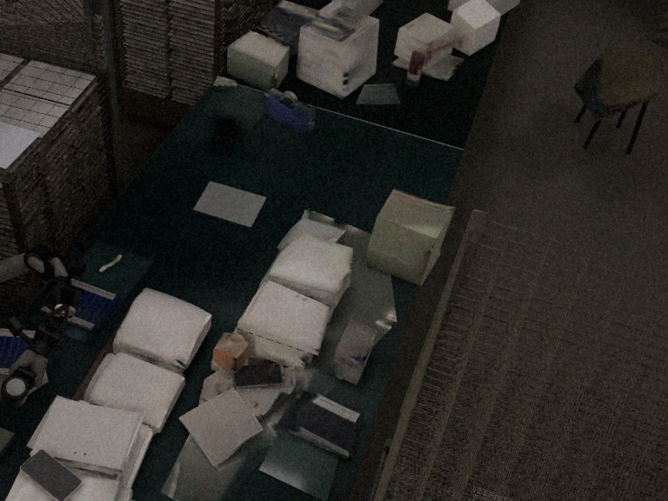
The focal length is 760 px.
<question>What's the camera's distance to the wire rack at column 39, row 187?</question>
<answer>about 239 cm</answer>
<question>What's the camera's distance to the point at column 232, row 495?</question>
<answer>about 210 cm</answer>
<question>What's the camera's distance to the dark phone at column 33, row 469?</question>
<answer>about 189 cm</answer>
<question>What's the camera's distance to the point at column 84, row 282?</question>
<answer>about 255 cm</answer>
<question>What's the camera's distance to the point at column 325, row 23?</question>
<answer>about 345 cm</answer>
